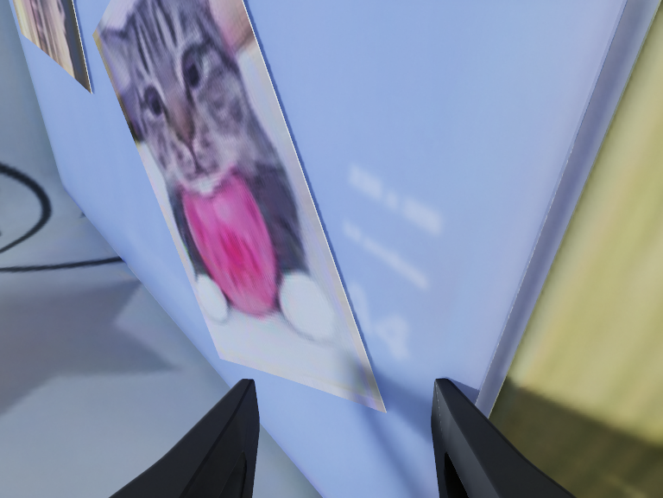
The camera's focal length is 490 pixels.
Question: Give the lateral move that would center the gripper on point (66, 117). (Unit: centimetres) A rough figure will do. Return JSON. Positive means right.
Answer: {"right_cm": -15}

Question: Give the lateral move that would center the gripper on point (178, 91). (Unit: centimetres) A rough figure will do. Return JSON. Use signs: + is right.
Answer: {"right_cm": -5}

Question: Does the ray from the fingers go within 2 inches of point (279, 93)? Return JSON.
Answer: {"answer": false}

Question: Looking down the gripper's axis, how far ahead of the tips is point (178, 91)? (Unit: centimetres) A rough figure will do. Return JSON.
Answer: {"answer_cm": 8}

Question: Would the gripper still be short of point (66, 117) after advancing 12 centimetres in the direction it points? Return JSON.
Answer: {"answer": true}

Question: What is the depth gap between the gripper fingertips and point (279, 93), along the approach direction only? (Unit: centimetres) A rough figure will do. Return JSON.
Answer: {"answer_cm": 4}

